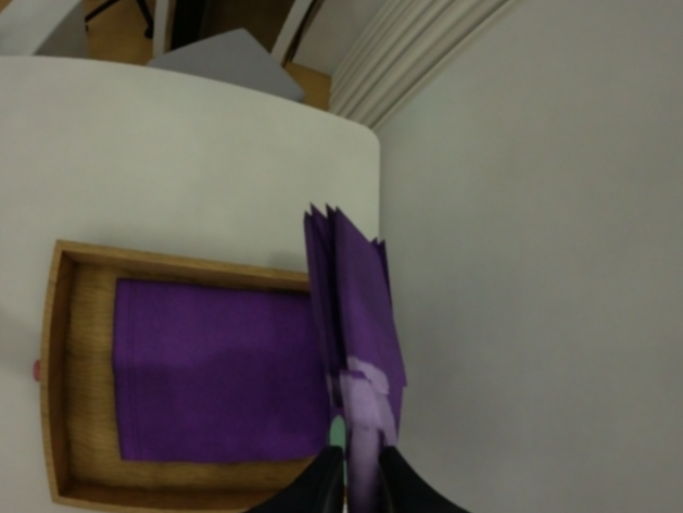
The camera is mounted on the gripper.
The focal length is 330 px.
What's the range from the camera to the box at x=87, y=333?
Options: 22 cm | 14 cm
22 cm
Let me know the depth of the spot at x=188, y=237.
Options: 8 cm | 29 cm | 15 cm | 56 cm
29 cm
Estimate the true distance between the spot at x=188, y=237 and the box at x=87, y=333.
Options: 23 cm | 13 cm
13 cm
Not the pixel distance, the real one: how far is the spot at x=62, y=71 from the spot at x=144, y=453?
Options: 21 cm | 43 cm | 87 cm | 178 cm
43 cm
How far off is the spot at x=368, y=142 from whoever took this picture?
Options: 76 cm | 42 cm | 23 cm
42 cm
How far away does the spot at x=77, y=49 sit from the point where this was shot?
Options: 45 cm | 71 cm
71 cm
Estimate the distance that separates the spot at x=324, y=158 and the spot at x=77, y=49.
Options: 111 cm | 17 cm | 59 cm | 32 cm
111 cm
In this image, which is closer: the spot at x=324, y=158 or the spot at x=144, y=453?
Options: the spot at x=144, y=453 | the spot at x=324, y=158
the spot at x=144, y=453
